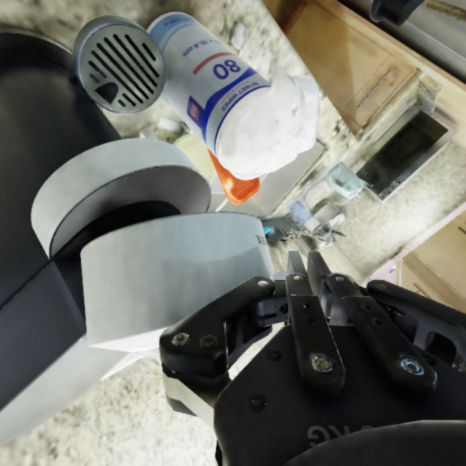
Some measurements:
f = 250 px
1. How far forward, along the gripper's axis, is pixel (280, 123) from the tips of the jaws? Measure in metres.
roughly 0.104 m
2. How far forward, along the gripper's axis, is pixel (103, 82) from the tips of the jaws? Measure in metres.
roughly 0.131 m
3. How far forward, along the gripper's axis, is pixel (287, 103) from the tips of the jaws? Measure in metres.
roughly 0.097 m
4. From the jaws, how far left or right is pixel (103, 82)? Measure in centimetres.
18.8 cm left
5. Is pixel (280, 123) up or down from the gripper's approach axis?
up
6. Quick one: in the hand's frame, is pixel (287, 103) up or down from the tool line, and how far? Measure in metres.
0.114 m up
